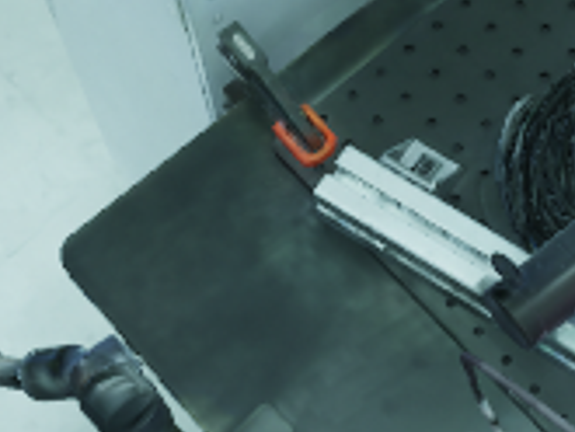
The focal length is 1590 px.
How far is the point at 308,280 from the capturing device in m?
1.03

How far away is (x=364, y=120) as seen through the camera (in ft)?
3.48

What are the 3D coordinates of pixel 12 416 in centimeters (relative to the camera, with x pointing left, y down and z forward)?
(30.7, 22.3, 175.7)

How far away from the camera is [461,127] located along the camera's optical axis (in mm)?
1053

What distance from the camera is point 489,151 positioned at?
3.426 feet

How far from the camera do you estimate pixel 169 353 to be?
3.342 ft

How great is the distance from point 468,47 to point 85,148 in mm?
883

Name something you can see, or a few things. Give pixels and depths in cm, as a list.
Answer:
- black cylinder (555,273): 92.7 cm

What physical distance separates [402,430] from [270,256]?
0.477 feet

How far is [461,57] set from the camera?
1073 mm

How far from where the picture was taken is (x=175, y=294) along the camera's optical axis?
103.4 centimetres

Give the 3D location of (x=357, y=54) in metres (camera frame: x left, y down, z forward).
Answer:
(-0.047, -0.110, 1.092)

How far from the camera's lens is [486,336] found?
0.99 m
